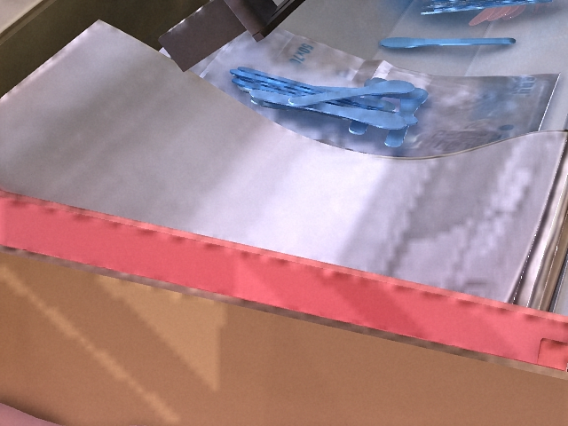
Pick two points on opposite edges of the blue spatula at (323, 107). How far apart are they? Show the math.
True span: about 12.2 cm
Edge pixels: (249, 93), (406, 124)
Apparent span = sqrt((406 - 249)^2 + (124 - 93)^2) = 160 px
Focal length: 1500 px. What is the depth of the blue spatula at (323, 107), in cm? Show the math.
Distance = focal length * true span / apparent span = 1500 * 12.2 / 160 = 114.4 cm
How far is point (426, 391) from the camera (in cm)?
64.5
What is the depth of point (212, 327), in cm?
66.3
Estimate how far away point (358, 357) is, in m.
0.65
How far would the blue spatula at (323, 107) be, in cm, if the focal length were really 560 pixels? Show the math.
Distance = focal length * true span / apparent span = 560 * 12.2 / 160 = 42.7 cm
